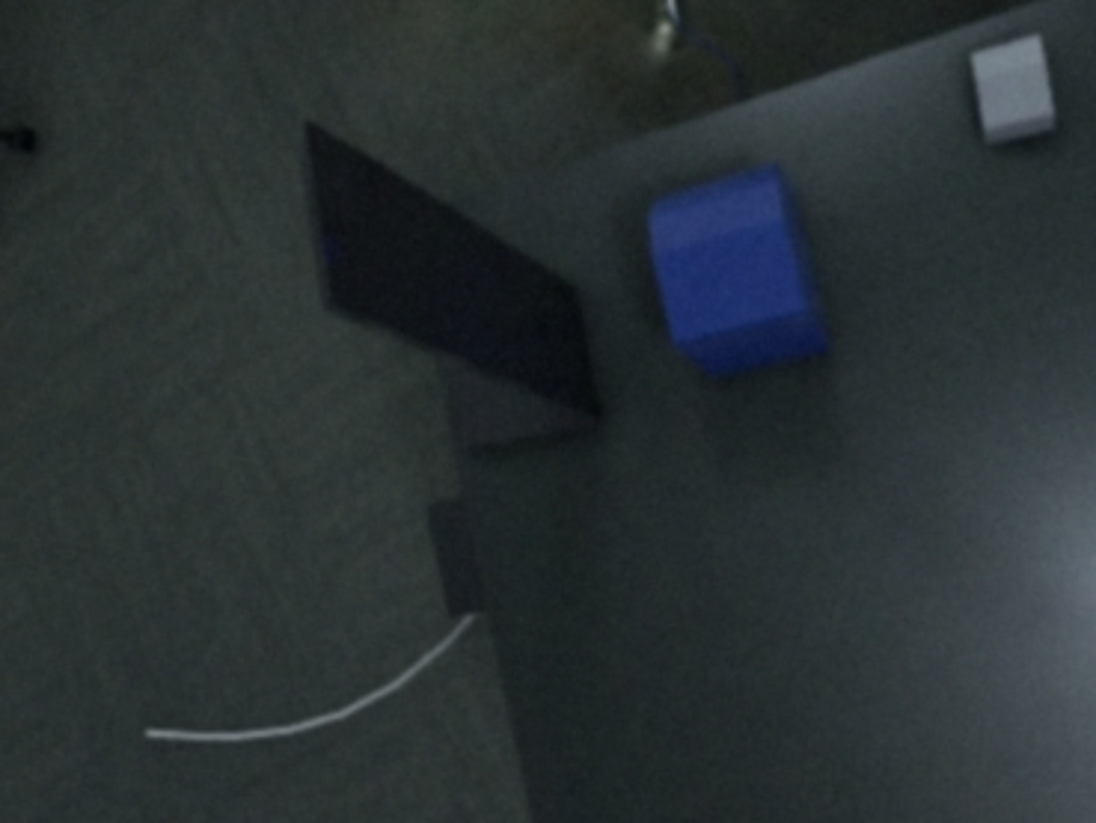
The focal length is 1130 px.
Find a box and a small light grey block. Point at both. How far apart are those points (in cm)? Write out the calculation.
Box: at (747, 254), depth ≈ 73.6 cm
Small light grey block: at (1017, 78), depth ≈ 77.4 cm
Difference in the image plane ≈ 22.9 cm
Depth difference = 77.4 − 73.6 = 3.8 cm
Distance = √(difference in the image plane² + depth difference²) = √(22.9² + 3.8²) = 23.2 cm
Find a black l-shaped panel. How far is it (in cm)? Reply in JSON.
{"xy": [518, 322], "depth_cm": 76.4}
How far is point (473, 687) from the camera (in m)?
1.759
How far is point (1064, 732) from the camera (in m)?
0.748
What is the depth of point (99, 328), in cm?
212.9
